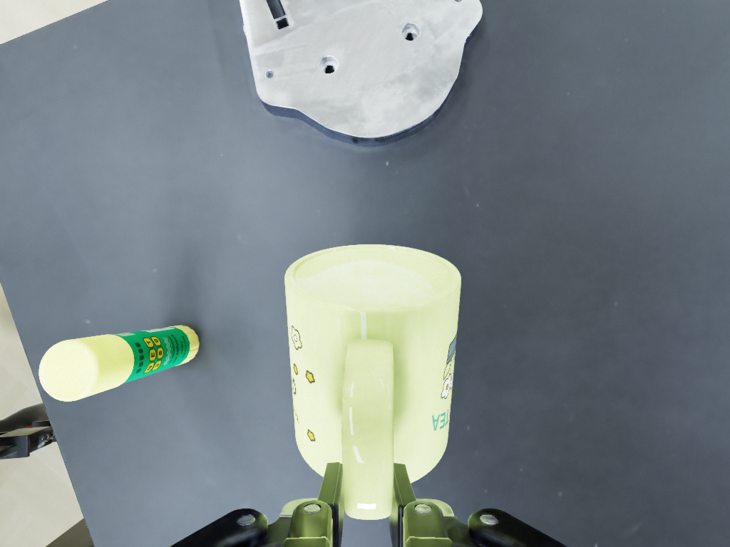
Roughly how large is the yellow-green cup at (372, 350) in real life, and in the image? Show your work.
Physical span: about 12.9 cm
Edge pixels: (372, 244), (372, 519)
Apparent span = 519 - 244 = 275 px
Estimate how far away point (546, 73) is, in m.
0.31
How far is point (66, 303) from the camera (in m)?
0.31
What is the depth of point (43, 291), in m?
0.31
